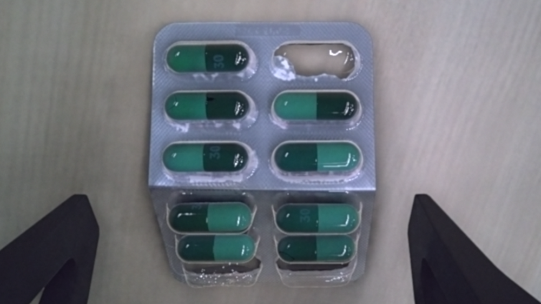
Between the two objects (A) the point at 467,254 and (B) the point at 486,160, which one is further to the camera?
(B) the point at 486,160

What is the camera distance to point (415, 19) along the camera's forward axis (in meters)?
0.136

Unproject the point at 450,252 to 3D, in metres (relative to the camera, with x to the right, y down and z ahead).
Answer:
(0.034, 0.019, 0.097)

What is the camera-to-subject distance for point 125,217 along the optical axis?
6.08 inches

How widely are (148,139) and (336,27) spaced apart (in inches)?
2.34

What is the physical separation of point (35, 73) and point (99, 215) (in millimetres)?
43

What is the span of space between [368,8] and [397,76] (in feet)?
0.064

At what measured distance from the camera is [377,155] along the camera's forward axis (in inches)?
5.78

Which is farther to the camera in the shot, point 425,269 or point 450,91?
point 450,91

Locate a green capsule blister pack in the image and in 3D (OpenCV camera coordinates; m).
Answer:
[261,195], at (-0.002, 0.011, 0.132)

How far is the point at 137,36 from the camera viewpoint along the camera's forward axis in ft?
0.459

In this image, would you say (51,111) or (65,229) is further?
(51,111)

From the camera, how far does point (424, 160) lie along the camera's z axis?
14.7 centimetres

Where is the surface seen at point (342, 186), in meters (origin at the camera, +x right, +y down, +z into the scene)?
(0.018, 0.008, 0.129)

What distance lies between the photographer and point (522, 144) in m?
0.144

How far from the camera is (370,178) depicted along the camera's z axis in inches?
5.09

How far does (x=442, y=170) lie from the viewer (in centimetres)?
14.7

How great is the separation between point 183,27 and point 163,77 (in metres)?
0.014
